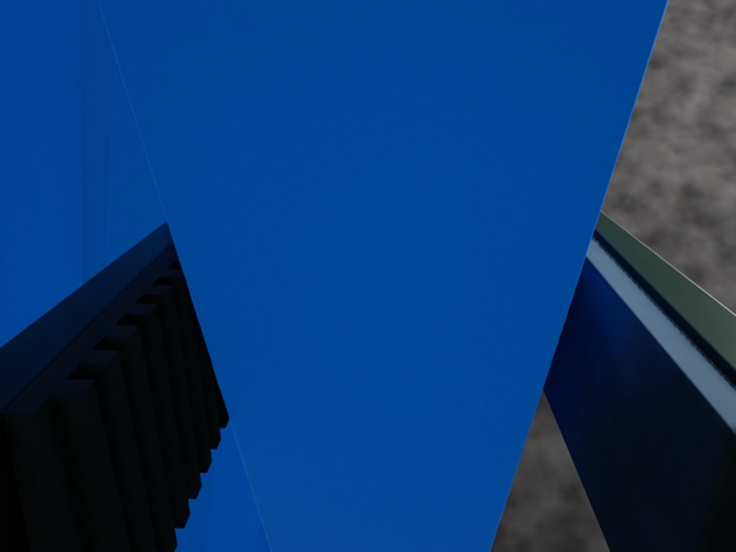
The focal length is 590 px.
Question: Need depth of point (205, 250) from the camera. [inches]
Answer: 2.2in

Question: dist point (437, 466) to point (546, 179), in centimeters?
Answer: 4.2cm

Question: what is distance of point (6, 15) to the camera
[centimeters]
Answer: 15.6cm

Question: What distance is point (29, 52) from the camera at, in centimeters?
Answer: 16.5cm

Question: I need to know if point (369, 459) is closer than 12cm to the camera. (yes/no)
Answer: yes

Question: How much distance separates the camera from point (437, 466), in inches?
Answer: 2.8in

